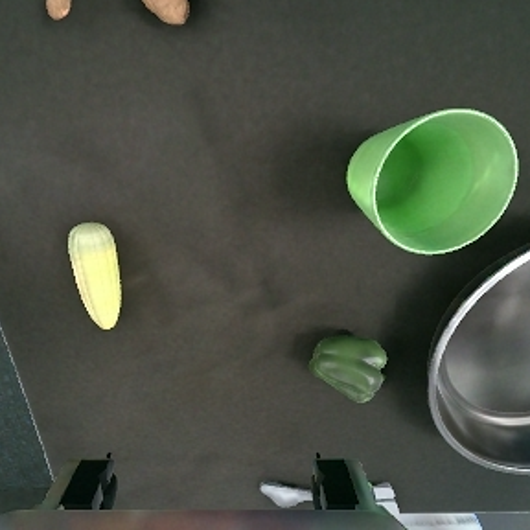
- Is the fingertip distance to the frying pan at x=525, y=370 shorter than 0.18 metres? Return a boolean.
- false
- What is the lateral distance, with direction, from the gripper tips to the green cup at x=392, y=179?
- right: 0.126 metres
- Identify whether the yellow corn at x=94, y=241 is left or right of the gripper in the image.
- left
- How far do the fingertips need to slide left or right to match up with the dark green capsicum?
- right: 0.102 metres
